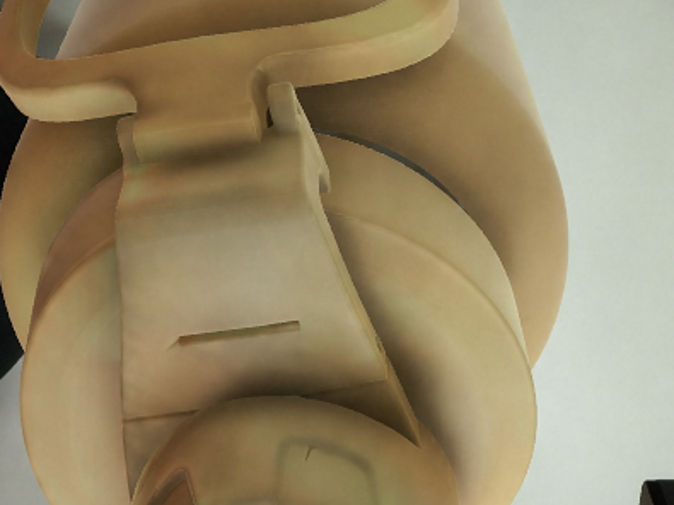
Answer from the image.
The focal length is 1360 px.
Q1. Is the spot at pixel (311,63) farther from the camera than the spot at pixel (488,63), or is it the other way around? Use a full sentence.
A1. Of the two, the spot at pixel (311,63) and the spot at pixel (488,63), the farther is the spot at pixel (488,63).

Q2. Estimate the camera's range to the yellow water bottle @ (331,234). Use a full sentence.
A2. By my estimate, the yellow water bottle @ (331,234) is 0.162 m from the camera.

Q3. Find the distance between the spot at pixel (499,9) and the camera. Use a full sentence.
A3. From the viewpoint of this photo, the spot at pixel (499,9) is 0.252 m away.

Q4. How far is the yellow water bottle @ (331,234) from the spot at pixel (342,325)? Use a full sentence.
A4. Between the yellow water bottle @ (331,234) and the spot at pixel (342,325), the distance is 0.011 m.

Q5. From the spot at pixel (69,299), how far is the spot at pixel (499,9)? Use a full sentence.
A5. Measured in 3D, the distance from the spot at pixel (69,299) to the spot at pixel (499,9) is 0.115 m.

